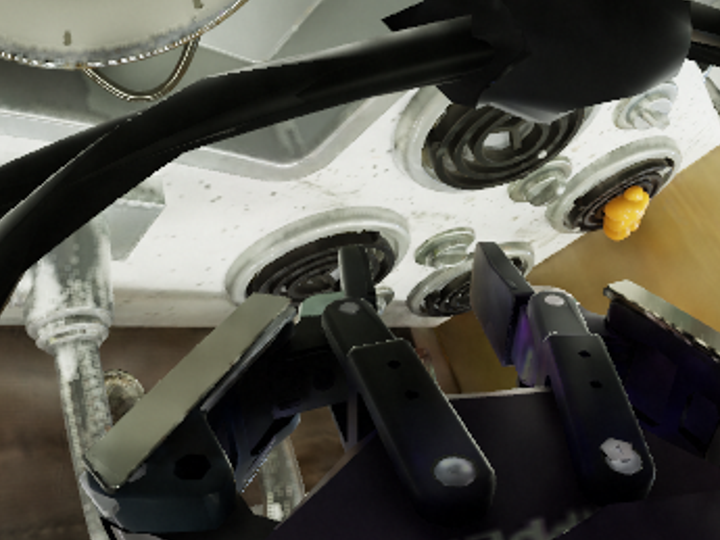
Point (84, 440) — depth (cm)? 19
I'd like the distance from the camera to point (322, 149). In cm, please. 28
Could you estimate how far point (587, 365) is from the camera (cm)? 10
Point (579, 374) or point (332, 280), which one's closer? point (579, 374)
